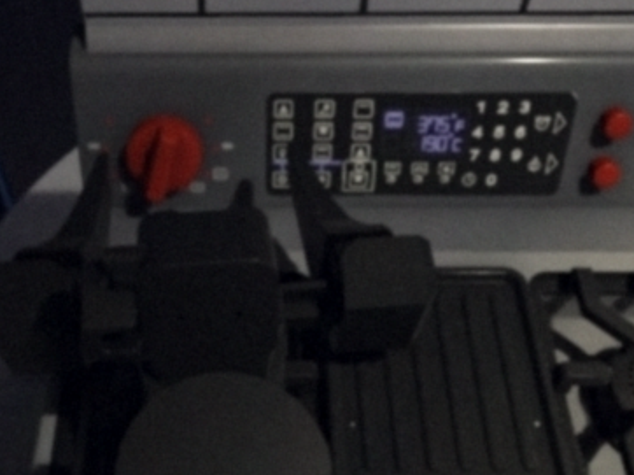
Ranking the surface at x=209, y=428 and the surface at x=408, y=28 by distance from the camera, which comes out farther?
a: the surface at x=408, y=28
b: the surface at x=209, y=428
Answer: a
Quick one: depth of the surface at x=197, y=6?
a: 16 in
b: 29 in
Answer: a
The surface at x=32, y=219 to the surface at x=394, y=435, how far?
a: 237 in
b: 53 in
c: 25 in
d: 112 in
Answer: c
Quick one: depth of the surface at x=394, y=435?
a: 27 in
b: 8 in
c: 15 in
d: 4 in
Answer: c
distance camera the surface at x=98, y=298
a: 6 in
b: 10 in
Answer: b
